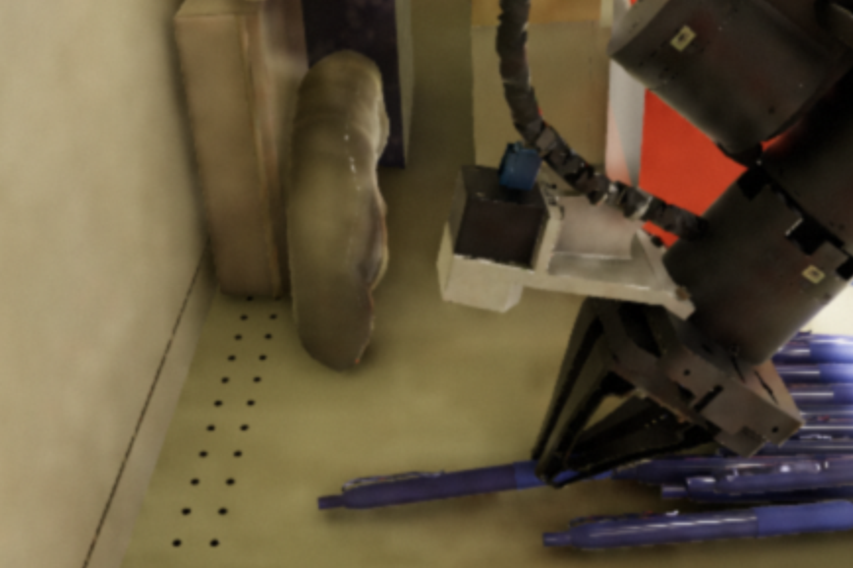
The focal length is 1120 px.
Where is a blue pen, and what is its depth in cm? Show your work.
Location: (494, 480)
Opposite edges: (318, 499), (534, 472)
Size in the image = √((534 - 318)² + (499 - 472)²) = 218 px
Actual size ≈ 9.5 cm
Depth = focal length × actual size / size in the image = 1120 × 9.5 / 218 = 48.8 cm
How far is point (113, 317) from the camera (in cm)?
48.1
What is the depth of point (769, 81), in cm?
37.3
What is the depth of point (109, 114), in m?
0.481
